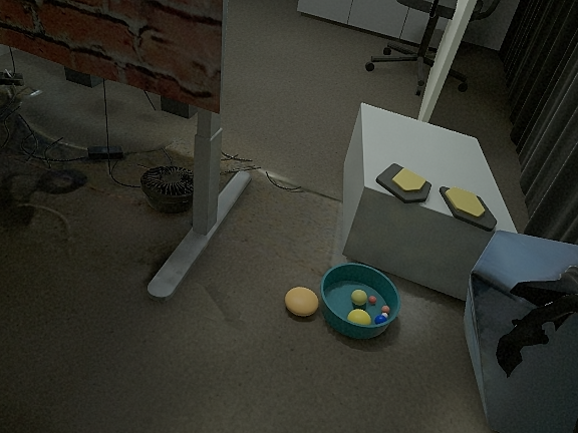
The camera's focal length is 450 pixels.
Is the white block at pixel <403, 172> more distant from the camera than 2 metres? True or false? false
How big is the depth gap between the rounded tan toy at pixel <305, 298> and the blue bin at pixel <571, 292>? 0.37 metres more distance.
So how much further back is the spot at pixel <467, 263> than the spot at pixel <119, 368>, then? 0.25 metres, approximately.
How much distance separates the camera from the teal tub at pixel <374, 281>? 1.38 metres from the camera.
Find the depth of the spot at pixel <288, 255>. 1.46 metres, roughly.
depth of the spot at pixel <524, 392> Estimated at 1.02 metres.
Looking at this photo, what's the depth of the spot at pixel <296, 420>? It's roughly 1.05 metres from the lens.
